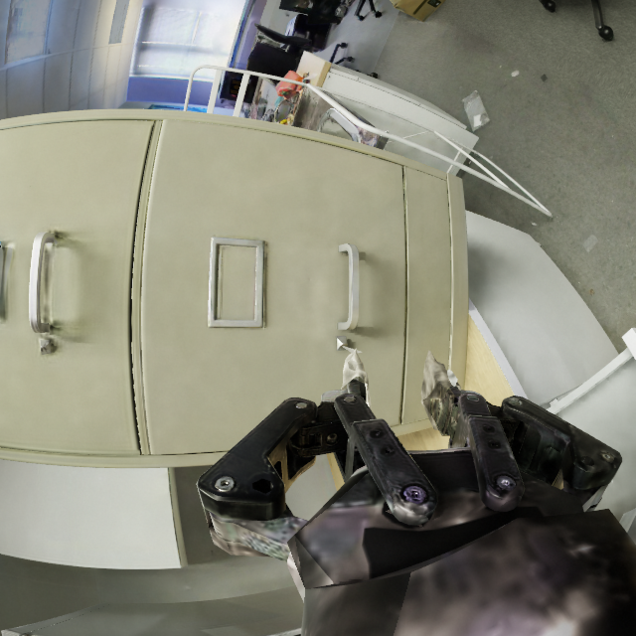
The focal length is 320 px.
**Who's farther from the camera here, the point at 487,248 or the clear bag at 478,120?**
the clear bag at 478,120

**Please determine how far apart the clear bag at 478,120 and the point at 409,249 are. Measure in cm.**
150.1 cm

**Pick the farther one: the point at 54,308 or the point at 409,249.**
the point at 409,249

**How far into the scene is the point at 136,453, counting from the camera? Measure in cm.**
26.6 cm

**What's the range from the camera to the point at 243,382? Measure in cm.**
31.2 cm

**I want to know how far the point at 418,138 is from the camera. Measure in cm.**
129.4 cm

